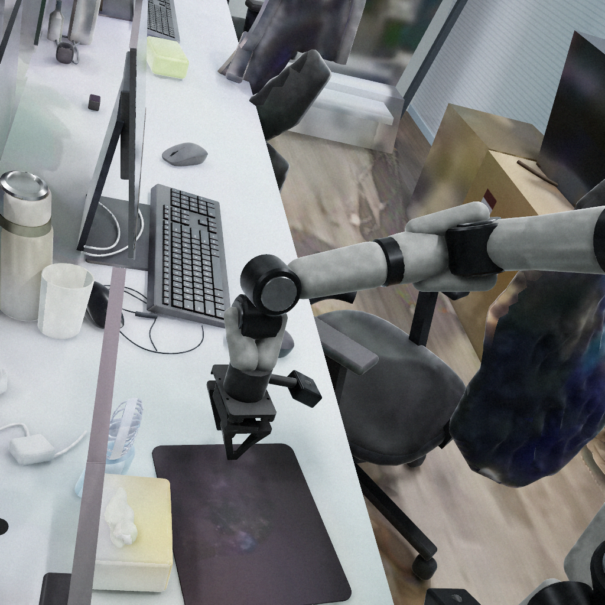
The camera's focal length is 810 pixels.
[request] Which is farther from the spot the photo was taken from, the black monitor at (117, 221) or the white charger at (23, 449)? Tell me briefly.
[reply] It's the black monitor.
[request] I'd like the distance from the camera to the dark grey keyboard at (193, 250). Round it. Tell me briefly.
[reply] That's 5 ft.
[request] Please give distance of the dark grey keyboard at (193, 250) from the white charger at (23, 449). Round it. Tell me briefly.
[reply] That's roughly 2 ft.
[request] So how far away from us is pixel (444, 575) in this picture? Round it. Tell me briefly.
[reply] Roughly 7 ft from the viewpoint.
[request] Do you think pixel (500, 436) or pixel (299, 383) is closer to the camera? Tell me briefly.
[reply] Pretty sure it's pixel (299, 383).
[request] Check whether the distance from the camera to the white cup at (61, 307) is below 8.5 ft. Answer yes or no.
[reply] yes
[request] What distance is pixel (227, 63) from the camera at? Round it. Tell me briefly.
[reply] Looks like 8 ft.
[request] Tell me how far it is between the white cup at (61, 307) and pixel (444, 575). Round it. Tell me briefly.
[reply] I'd say 5 ft.
